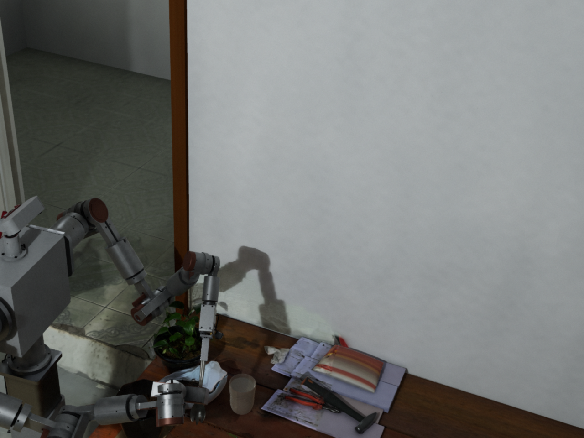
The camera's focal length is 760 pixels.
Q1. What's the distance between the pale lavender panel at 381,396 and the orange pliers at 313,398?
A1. My estimate is 25 centimetres.

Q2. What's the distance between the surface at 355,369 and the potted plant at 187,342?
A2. My estimate is 63 centimetres.

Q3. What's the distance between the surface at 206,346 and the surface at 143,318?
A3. My estimate is 31 centimetres.

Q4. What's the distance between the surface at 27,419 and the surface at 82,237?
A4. My estimate is 68 centimetres.

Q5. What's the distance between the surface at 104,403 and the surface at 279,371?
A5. My estimate is 91 centimetres.

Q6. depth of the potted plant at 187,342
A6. Somewhere near 273 centimetres.

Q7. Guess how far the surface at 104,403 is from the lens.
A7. Maybe 203 centimetres.

